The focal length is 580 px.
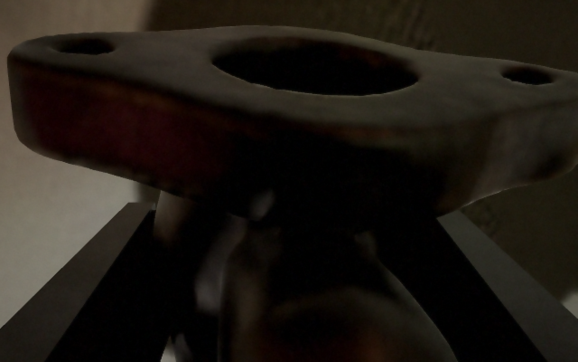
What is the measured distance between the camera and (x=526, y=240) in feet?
0.67

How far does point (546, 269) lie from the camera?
8.26 inches

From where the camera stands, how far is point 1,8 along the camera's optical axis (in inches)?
6.35

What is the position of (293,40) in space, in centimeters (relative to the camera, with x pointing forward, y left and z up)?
(6.2, 0.0, 1.5)

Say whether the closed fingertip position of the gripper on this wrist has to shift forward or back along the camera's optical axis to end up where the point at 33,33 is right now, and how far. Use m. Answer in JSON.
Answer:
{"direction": "forward", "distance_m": 0.081}

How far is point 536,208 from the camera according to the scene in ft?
0.66

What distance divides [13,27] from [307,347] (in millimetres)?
165

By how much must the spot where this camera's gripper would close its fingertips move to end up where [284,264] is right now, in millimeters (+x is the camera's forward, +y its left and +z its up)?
(-48, 0, 6)

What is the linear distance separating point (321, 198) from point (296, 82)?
2.7cm

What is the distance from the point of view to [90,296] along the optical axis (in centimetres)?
5.4

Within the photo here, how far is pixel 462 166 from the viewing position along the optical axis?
0.04 m

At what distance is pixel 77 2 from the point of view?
0.16 meters

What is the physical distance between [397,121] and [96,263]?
3.7 cm

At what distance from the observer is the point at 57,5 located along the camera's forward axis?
163 mm

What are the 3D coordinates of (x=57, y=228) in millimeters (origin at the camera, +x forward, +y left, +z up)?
(184, 73, -15)

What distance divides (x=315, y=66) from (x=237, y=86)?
2.1 cm

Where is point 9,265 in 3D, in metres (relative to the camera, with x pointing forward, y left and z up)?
(0.187, 0.089, -0.027)

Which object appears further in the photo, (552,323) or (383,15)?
(383,15)

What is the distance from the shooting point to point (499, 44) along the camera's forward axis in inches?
7.11

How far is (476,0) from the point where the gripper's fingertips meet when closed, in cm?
12.6

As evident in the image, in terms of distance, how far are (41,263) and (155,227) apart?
0.14 m

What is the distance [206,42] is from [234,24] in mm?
118

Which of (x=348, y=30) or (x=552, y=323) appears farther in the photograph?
(x=348, y=30)

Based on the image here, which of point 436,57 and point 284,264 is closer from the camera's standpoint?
point 284,264

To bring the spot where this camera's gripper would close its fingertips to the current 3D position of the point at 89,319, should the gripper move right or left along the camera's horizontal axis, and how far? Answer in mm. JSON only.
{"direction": "left", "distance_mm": 17}

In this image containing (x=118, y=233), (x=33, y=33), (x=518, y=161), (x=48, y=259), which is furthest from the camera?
(x=48, y=259)

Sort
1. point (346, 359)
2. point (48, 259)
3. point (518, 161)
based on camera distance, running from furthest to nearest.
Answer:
point (48, 259)
point (518, 161)
point (346, 359)
